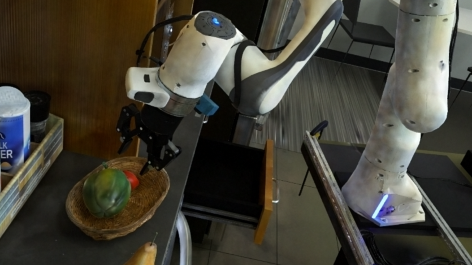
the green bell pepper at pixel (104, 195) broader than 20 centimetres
Nope
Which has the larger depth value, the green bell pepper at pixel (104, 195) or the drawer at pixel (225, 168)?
the drawer
